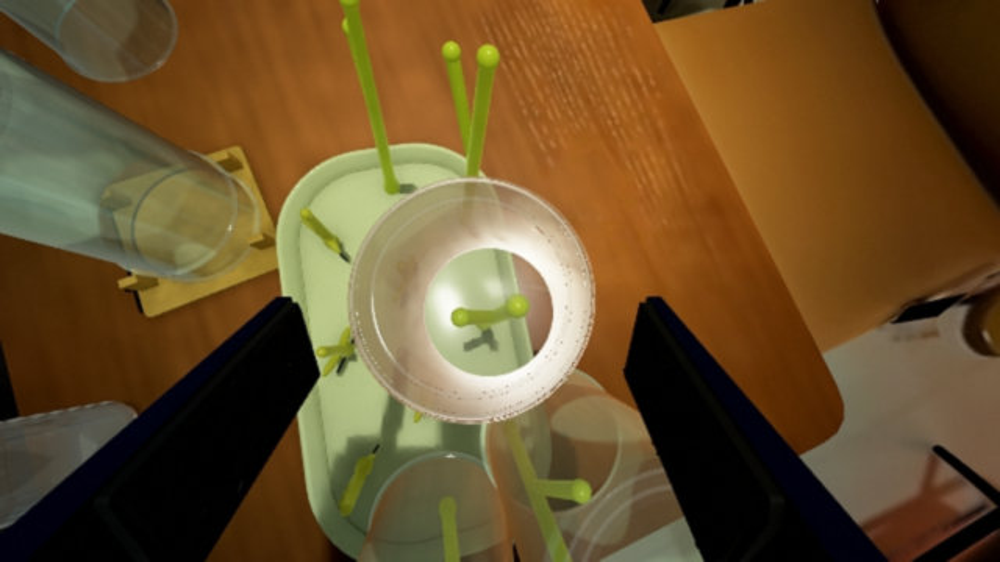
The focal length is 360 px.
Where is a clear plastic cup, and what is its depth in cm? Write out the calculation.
Pixel: (460, 311)
Edges: (346, 300), (595, 300)
Size in the image = 595 - 346 = 249 px
True size ~ 6.9 cm
Distance from the camera = focal length * true size / size in the image = 360 * 6.9 / 249 = 10.0 cm
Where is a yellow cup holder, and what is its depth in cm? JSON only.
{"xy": [150, 297], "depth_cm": 27.2}
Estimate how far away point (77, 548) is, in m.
0.045
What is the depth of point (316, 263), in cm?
26.8
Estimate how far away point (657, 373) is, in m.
0.080
